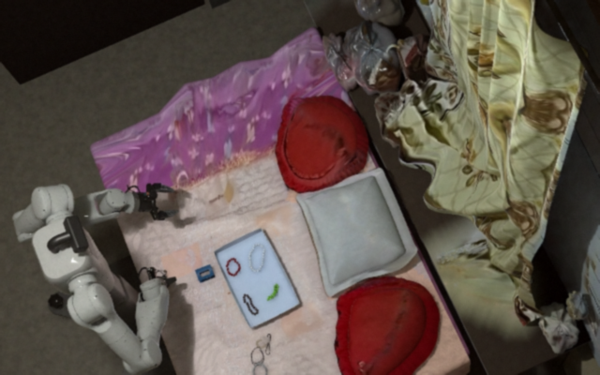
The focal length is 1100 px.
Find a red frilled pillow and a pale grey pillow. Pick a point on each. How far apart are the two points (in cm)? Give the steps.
Red frilled pillow: pixel (322, 143), depth ≈ 436.5 cm
Pale grey pillow: pixel (353, 234), depth ≈ 420.3 cm
Gap across the image ≈ 37.4 cm
Depth gap = 436.5 − 420.3 = 16.2 cm
Distance = √(gap across the image² + depth gap²) = √(37.4² + 16.2²) = 40.8 cm
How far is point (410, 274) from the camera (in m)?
4.244
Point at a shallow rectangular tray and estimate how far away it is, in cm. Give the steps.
Position in the image: (266, 277)
Edge pixels: (236, 239), (275, 316)
Size in pixels = √((275 − 236)² + (316 − 239)²) = 86 px
Actual size ≈ 35.0 cm
Distance from the camera = focal length × actual size / size in pixels = 1100 × 35.0 / 86 = 447.7 cm
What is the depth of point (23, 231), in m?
3.958
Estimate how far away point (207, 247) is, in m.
4.378
